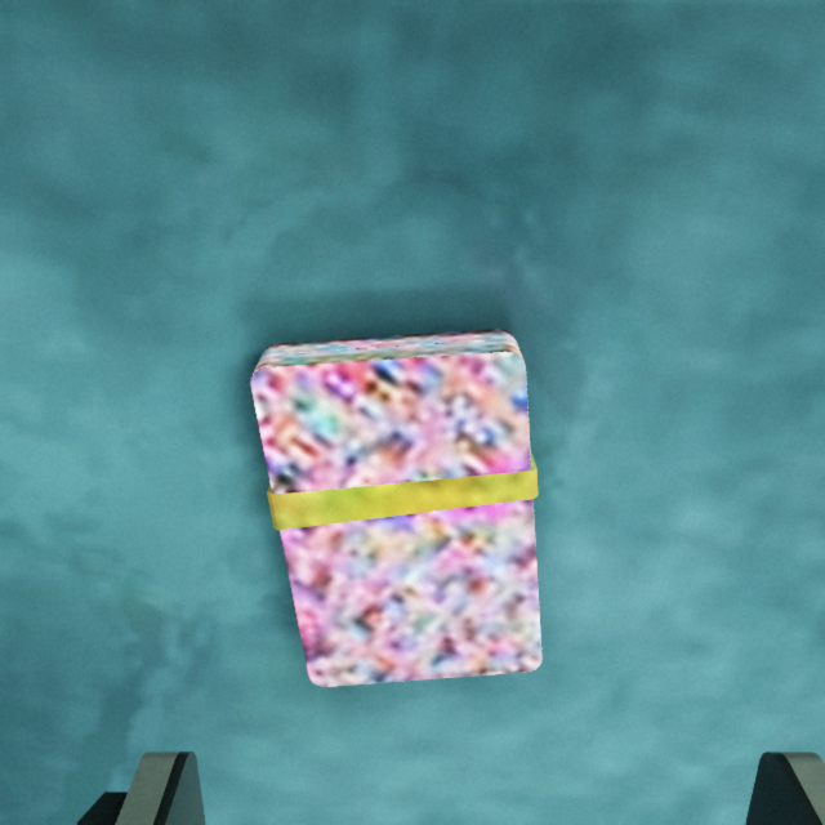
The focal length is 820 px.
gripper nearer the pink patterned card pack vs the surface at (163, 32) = pink patterned card pack
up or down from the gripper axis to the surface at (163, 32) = up
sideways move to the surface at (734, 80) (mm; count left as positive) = -53
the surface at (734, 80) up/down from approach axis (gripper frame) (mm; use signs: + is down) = -100
